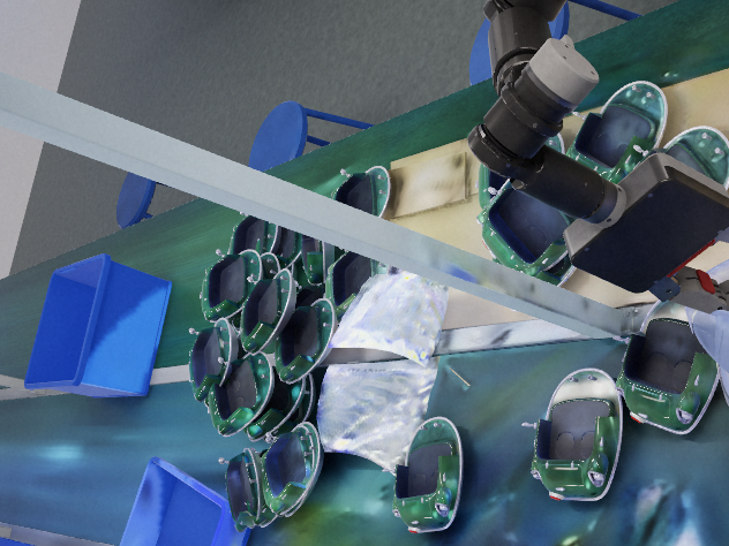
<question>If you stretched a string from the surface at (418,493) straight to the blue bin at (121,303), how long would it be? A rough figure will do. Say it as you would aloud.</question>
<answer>one hundred twenty-eight centimetres</answer>
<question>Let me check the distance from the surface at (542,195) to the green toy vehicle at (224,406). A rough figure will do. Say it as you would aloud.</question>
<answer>one hundred eighteen centimetres</answer>
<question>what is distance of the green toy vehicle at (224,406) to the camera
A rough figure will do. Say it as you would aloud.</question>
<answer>two hundred six centimetres</answer>
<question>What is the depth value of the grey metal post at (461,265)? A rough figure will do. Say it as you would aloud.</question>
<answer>one hundred thirty-two centimetres</answer>
